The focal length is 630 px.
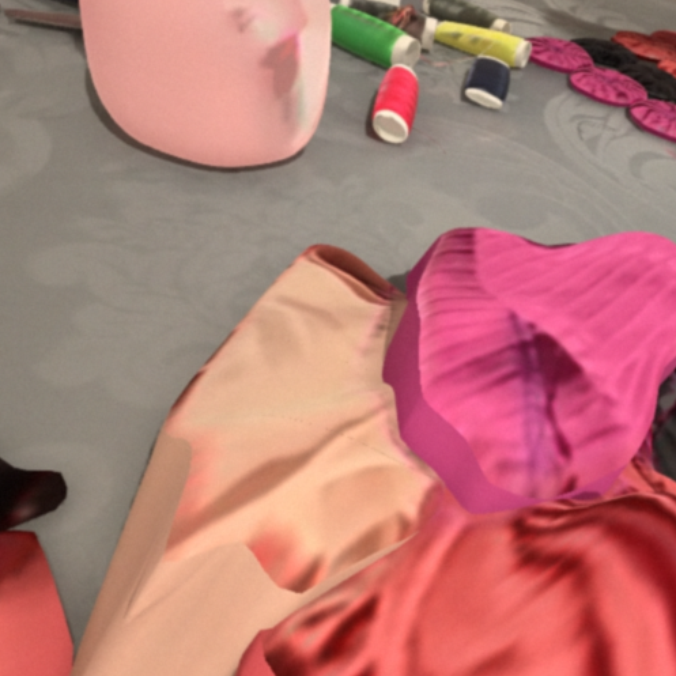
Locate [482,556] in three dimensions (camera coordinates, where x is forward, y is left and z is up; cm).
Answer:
(10.1, -2.5, -3.8)

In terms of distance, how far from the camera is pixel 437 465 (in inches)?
4.56

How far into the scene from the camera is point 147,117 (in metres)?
0.24

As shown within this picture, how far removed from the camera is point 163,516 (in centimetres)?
10.5

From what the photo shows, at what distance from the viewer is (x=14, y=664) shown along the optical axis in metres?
0.11

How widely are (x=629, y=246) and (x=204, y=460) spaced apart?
0.438 ft

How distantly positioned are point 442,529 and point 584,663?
0.03m

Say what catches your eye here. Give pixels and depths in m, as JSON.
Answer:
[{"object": "beige fabric", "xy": [301, 431], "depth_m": 0.115}, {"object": "pink jar", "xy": [226, 33], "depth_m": 0.220}]

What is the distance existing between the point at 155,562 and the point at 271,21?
188 mm

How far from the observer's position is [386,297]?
18.5 centimetres

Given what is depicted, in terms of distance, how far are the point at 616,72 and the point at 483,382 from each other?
1.204ft

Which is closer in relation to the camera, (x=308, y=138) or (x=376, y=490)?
(x=376, y=490)

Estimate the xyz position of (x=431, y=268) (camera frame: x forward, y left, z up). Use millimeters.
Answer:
(163, -25, 16)

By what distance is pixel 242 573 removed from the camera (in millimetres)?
95

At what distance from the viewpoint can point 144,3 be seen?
22.0 cm

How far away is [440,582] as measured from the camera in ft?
0.32
